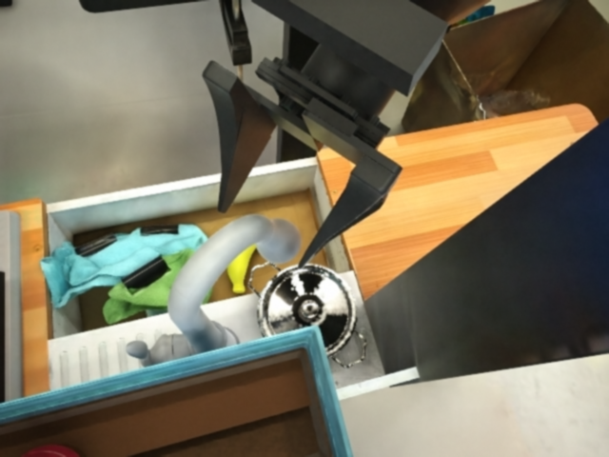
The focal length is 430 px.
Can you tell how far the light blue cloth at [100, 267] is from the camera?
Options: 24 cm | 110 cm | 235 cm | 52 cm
52 cm

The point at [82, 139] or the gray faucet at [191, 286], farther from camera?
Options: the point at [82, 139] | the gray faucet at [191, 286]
the point at [82, 139]

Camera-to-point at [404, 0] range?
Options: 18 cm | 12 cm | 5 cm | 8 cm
18 cm

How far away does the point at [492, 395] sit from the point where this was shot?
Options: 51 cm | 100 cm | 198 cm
100 cm

